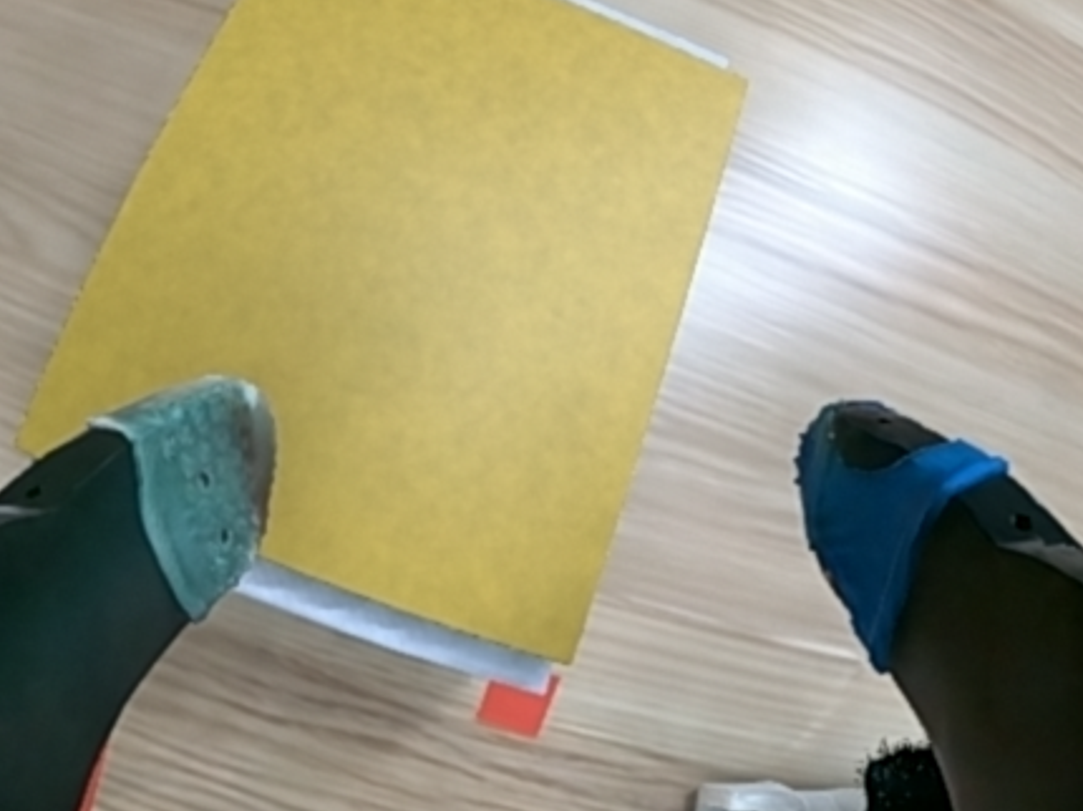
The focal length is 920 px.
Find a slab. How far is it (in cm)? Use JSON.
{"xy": [416, 288], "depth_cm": 17.6}
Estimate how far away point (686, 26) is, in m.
0.317
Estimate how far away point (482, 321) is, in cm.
17.8
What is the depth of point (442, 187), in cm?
18.3
